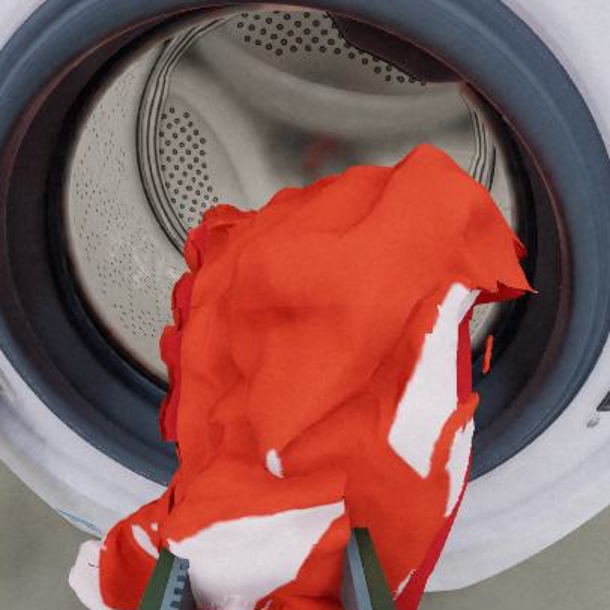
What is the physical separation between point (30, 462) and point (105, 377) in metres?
0.128

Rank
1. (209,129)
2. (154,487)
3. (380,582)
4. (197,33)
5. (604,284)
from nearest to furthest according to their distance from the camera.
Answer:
(380,582)
(604,284)
(154,487)
(197,33)
(209,129)

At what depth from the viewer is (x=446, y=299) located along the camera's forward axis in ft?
0.246

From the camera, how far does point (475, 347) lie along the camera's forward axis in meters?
0.241

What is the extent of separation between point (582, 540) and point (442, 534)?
69.2 centimetres

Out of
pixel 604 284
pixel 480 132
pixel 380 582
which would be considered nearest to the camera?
pixel 380 582

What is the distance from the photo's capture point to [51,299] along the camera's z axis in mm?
209

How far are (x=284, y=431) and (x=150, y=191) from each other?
51.8cm

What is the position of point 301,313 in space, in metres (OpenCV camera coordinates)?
(-0.001, 0.002, 0.080)

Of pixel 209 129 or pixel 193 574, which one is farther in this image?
pixel 209 129

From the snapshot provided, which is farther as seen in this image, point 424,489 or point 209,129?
point 209,129

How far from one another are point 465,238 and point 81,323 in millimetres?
276

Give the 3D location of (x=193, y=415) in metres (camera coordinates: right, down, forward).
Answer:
(-0.038, 0.038, 0.116)

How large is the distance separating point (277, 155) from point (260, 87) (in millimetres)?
91

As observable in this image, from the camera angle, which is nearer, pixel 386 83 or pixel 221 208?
pixel 221 208

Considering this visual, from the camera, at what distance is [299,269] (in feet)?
0.255

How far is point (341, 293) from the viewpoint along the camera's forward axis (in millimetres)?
73

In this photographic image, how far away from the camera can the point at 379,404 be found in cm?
7.9

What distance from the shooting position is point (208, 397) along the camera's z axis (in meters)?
0.115

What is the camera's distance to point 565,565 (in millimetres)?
409

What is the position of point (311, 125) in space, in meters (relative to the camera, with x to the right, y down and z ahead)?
(0.011, -0.213, 0.393)

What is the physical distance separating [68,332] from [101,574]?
184 mm

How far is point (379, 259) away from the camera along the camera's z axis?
7.1cm
